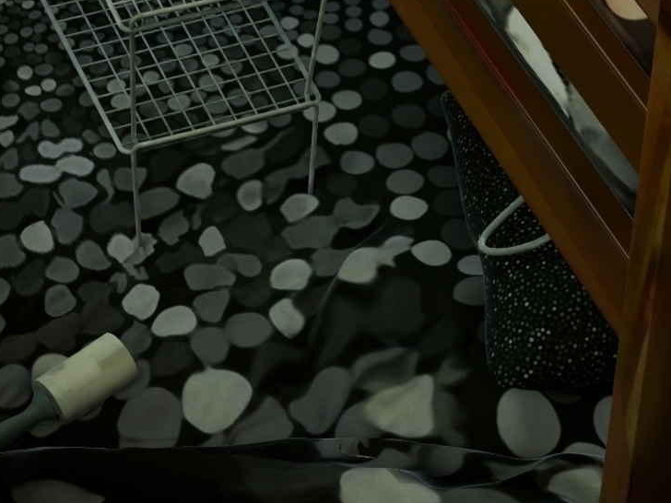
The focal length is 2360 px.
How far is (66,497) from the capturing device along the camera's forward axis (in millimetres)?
2437

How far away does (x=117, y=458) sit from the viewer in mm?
2478

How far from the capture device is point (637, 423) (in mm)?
1786

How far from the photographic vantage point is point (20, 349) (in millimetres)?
2625

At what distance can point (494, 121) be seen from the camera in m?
1.946

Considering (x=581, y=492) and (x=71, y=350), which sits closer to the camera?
(x=581, y=492)

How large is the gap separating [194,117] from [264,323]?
0.336 m

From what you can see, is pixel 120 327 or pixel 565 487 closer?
pixel 565 487

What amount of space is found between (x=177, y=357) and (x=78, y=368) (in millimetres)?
113

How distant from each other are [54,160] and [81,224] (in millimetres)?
113

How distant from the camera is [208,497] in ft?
7.958

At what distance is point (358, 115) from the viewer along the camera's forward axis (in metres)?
2.871

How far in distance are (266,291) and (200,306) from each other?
8.1cm

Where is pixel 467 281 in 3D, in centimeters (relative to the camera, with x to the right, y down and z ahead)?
(15.0, 3.4, 267.4)

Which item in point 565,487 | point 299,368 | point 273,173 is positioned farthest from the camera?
point 273,173

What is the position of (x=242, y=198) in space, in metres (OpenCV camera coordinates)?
(-0.110, -0.063, 2.788)

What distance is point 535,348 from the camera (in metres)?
2.537
